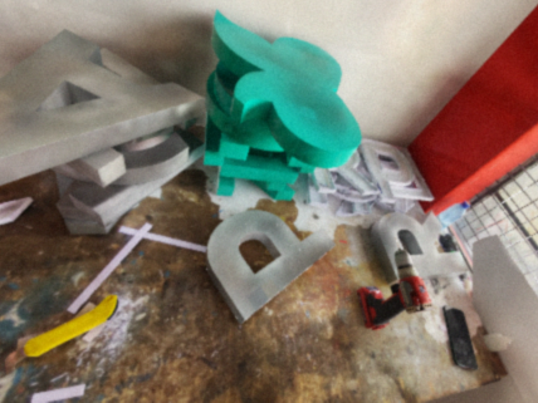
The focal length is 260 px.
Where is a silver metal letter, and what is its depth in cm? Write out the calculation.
Position in the image: (250, 225)
Endpoints: (231, 216), (288, 284)
Apparent size = sqrt((288 - 231)^2 + (284 - 216)^2) = 89 px
True size: about 23.9 cm
Distance = focal length * true size / apparent size = 260 * 23.9 / 89 = 69.8 cm
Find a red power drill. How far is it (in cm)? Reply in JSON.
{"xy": [373, 310], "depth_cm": 69.5}
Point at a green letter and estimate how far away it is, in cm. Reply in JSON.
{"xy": [221, 117], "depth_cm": 59.9}
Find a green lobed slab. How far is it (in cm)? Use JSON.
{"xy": [317, 114], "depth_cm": 55.0}
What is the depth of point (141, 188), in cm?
56.8
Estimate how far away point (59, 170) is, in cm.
50.6
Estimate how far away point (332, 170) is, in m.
0.93
